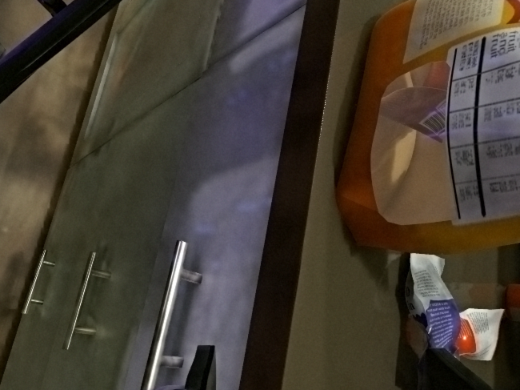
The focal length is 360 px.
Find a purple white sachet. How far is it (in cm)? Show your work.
Location: (426, 303)
Endpoints: (410, 313), (455, 301)
Span in the image = √((455 − 410)² + (313 − 301)²) = 47 px
Physical span ≈ 4.2 cm
Depth = focal length × physical span ÷ span in the image = 360 × 4.2 ÷ 47 = 32.2 cm
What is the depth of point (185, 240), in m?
0.38
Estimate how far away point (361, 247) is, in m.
0.29
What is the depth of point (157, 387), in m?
0.34
